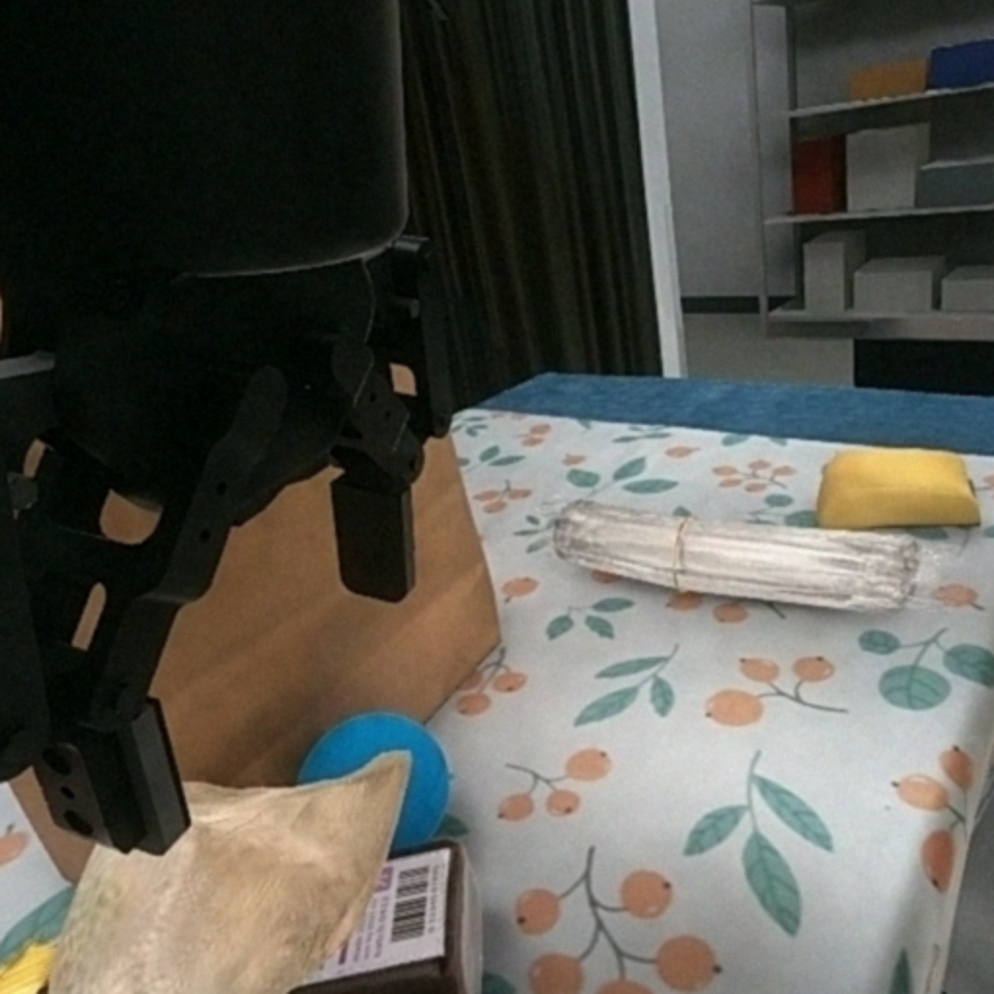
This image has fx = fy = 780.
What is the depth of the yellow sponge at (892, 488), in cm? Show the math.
Physical size ≈ 10.7 cm
Edge pixels: (818, 490), (974, 486)
Size in the image = √((974 − 818)² + (490 − 486)²) = 156 px
Distance = focal length × physical size ÷ size in the image = 780 × 10.7 ÷ 156 = 53.5 cm
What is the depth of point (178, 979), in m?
0.203
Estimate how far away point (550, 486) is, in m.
0.670
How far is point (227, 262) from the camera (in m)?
0.120
